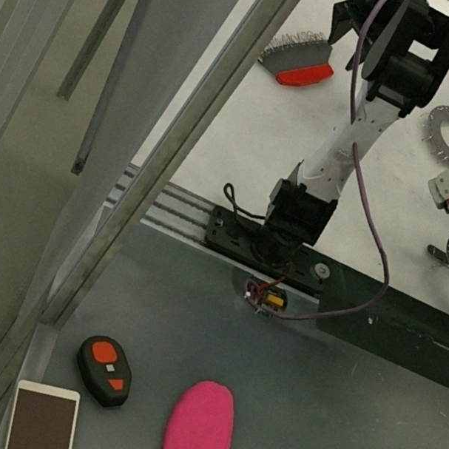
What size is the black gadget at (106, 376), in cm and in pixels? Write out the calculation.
Actual size ≈ 9.6 cm
Edge pixels: (93, 335), (117, 406)
Size in pixels = √((117 - 93)² + (406 - 335)²) = 75 px
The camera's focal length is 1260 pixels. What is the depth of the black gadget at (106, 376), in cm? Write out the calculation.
Distance from the camera = focal length · actual size / size in pixels = 1260 · 9.6 / 75 = 161.3 cm
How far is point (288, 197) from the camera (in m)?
1.781
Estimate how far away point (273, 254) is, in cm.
184.2
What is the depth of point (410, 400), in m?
1.877
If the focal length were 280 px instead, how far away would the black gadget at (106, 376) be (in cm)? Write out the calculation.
Distance from the camera = focal length · actual size / size in pixels = 280 · 9.6 / 75 = 35.8 cm
